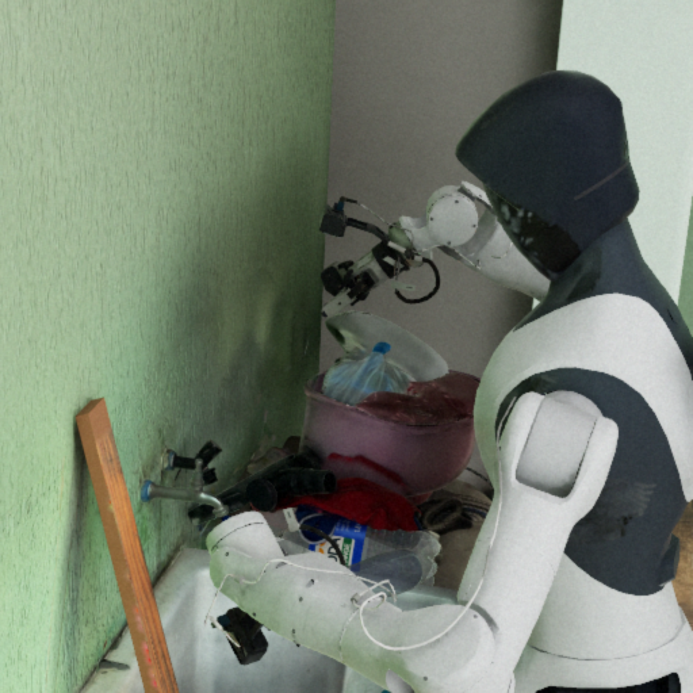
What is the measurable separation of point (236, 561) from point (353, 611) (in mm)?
168

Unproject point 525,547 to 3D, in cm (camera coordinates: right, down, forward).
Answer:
(19.0, 21.3, 168.4)

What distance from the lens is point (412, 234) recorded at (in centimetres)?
239.5

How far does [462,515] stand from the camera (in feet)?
8.723

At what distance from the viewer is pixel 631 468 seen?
6.229 ft

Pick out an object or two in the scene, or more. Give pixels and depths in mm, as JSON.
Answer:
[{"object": "pink container", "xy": [451, 406], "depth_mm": 2456}, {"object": "red cloth", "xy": [394, 512], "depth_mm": 2391}, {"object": "tall wooden plank", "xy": [150, 663], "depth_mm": 1918}, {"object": "grey metal wall tap", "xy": [195, 492], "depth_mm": 2208}]

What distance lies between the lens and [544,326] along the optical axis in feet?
6.339

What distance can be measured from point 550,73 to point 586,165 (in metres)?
0.127

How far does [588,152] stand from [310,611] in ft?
2.063

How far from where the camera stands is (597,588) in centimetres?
198.3

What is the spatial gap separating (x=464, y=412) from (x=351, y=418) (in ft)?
0.585

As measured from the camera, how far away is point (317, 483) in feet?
7.862

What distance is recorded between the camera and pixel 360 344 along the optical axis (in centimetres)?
270.8

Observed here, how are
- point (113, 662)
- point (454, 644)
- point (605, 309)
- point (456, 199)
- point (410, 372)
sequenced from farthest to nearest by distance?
point (410, 372) → point (456, 199) → point (113, 662) → point (605, 309) → point (454, 644)

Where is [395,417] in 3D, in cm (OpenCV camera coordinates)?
(7.5, 10.9, 242.4)

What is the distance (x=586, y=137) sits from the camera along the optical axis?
187.3 centimetres

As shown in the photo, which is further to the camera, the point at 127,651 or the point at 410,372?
the point at 410,372

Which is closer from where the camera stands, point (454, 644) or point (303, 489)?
point (454, 644)
